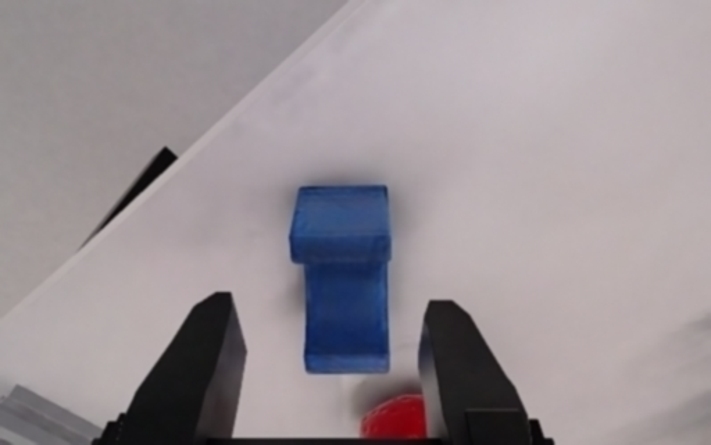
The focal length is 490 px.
**What's the length of the vector from the point at (213, 346) to the blue block @ (349, 317)? Reply in plain English.**
I'd say 66mm.

**camera distance: the point at (186, 277) less than the point at (213, 346)? Answer yes or no.**
no

**How far into the scene is the point at (340, 181), counting from the camera? Reply in plain English.**
About 163mm from the camera.

**Quick one: depth of the blue block @ (349, 317)? Reply in plain English.**
About 174mm from the camera.

